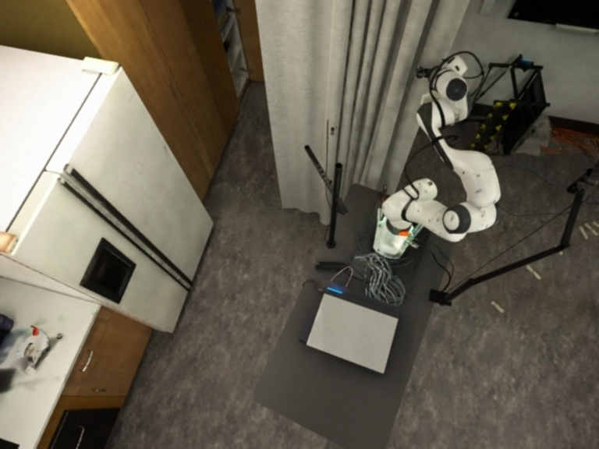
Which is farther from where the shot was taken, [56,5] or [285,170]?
[285,170]

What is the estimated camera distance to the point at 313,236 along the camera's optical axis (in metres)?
3.097

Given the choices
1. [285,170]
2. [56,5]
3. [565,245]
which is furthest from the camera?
[285,170]

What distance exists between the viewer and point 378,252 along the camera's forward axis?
1.965m

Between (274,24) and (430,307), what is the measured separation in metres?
1.434

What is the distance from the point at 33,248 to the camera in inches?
54.40

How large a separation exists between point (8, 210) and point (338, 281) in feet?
4.477

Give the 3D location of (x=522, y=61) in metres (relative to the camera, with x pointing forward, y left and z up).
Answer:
(2.784, -1.547, 1.130)

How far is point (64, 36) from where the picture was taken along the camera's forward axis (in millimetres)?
1665

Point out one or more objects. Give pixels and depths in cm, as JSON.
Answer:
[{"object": "light grey rectangular panel", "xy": [347, 324], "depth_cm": 174.3}, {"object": "brown cabinet door", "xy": [169, 12], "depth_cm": 211.0}]

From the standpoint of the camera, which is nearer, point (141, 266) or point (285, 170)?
point (141, 266)

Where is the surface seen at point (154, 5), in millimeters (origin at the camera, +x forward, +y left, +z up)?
(1973, 712, 1081)

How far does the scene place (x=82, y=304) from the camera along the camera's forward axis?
2059mm

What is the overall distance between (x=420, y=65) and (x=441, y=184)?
176.4 centimetres

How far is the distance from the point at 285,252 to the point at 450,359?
1373mm

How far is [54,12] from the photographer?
5.101ft

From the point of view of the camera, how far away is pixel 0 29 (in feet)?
5.695

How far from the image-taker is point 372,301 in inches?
71.83
